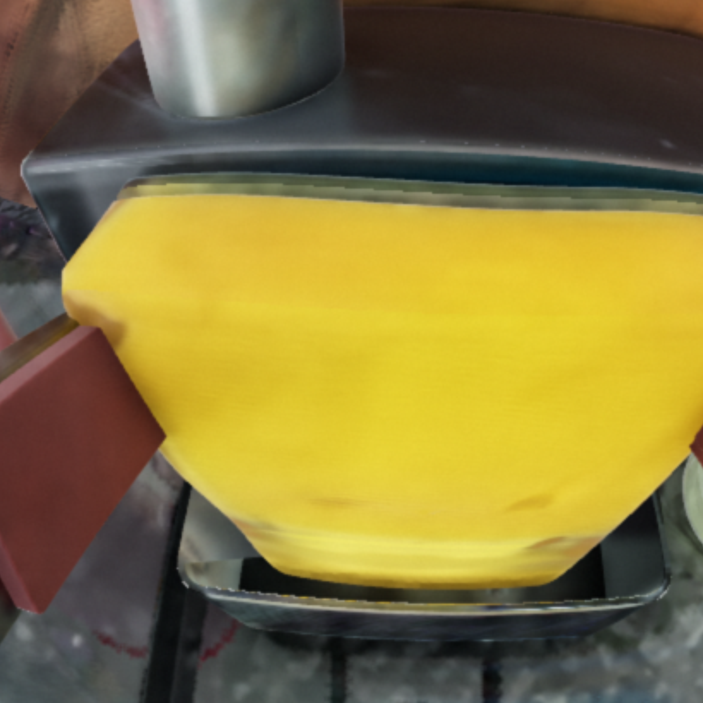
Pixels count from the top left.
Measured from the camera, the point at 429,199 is 2.5 in away.
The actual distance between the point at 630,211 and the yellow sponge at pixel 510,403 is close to 1.1 in.
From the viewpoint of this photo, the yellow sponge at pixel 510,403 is 2.5 in away.
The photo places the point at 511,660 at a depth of 6.3 in.
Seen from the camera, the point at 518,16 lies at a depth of 3.7 in.
